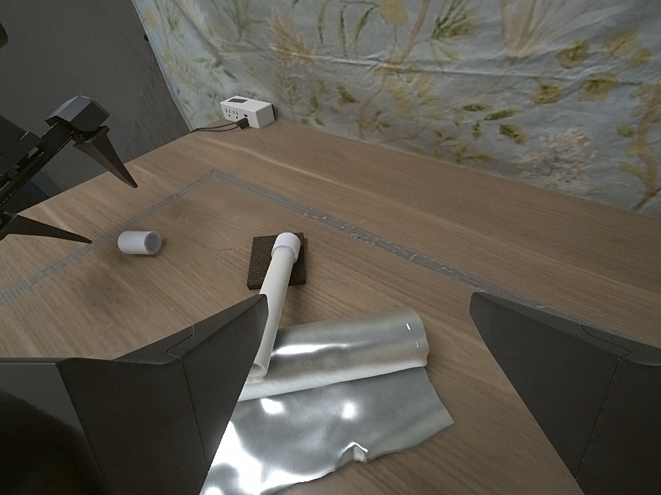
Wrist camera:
Q1. Which one is more in the foreground, the short white hollow cylinder at pixel 126,239 or the spot at 341,363?
A1. spot at 341,363

Q2. Is it the spot at 319,334 or the white power strip at pixel 261,114 that's farther from the camera?
A2. white power strip at pixel 261,114

Q3. how much further back is the spot at 20,204 compared to the spot at 436,70
(Unit: millimeters) Just the number.
A3. 876

Q4. I need to know: is the spot at 655,188 over 800 mm from the camera?
A4. nope

Q5. How much distance lies between the short white hollow cylinder at pixel 126,239 and the white power strip at pixel 261,114, point to point? (Unit: millimeters) Just the number.
A5. 446

Q6. Compared with the spot at 480,479, is the spot at 538,141 closer to the camera?
A6. nope

